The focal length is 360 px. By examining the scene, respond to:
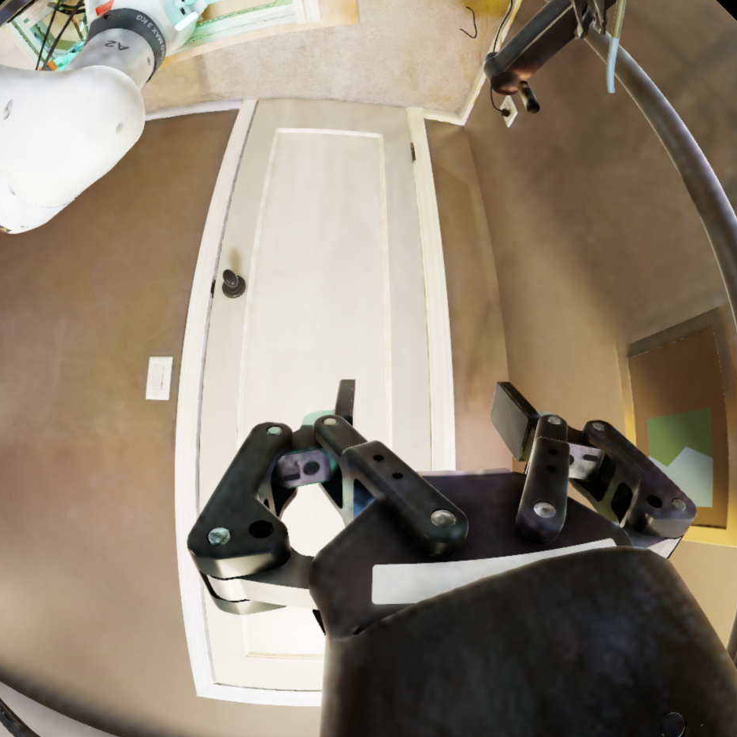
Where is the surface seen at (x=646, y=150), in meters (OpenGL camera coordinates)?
(0.494, 0.389, -0.417)

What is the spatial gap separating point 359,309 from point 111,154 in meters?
0.80

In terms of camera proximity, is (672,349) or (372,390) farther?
(372,390)

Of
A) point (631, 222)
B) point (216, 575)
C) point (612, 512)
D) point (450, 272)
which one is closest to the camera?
point (216, 575)

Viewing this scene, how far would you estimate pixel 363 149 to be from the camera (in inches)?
44.37

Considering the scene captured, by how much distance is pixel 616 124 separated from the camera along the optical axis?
0.47 metres

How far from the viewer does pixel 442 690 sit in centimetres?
2.8

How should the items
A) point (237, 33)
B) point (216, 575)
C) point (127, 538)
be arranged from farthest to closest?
point (127, 538) → point (237, 33) → point (216, 575)

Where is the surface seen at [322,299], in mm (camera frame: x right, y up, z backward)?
(-127, 190, -972)

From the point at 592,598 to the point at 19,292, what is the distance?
5.044ft

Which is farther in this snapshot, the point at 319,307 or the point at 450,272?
the point at 450,272

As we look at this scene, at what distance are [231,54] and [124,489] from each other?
1489mm

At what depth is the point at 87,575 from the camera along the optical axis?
0.69m

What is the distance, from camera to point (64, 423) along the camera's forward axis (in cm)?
77.7

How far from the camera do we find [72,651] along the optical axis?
0.60 metres

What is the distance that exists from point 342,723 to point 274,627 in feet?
3.25

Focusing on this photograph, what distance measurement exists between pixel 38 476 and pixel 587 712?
127.4cm

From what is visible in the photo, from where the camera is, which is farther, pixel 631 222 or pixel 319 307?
pixel 319 307

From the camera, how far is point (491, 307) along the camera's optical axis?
103.2cm

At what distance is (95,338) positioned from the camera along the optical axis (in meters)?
0.85

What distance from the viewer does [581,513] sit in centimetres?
7.8

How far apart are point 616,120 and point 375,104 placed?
1.03 m

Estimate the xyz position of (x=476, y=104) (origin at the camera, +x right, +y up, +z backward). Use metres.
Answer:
(0.422, 1.023, -1.083)
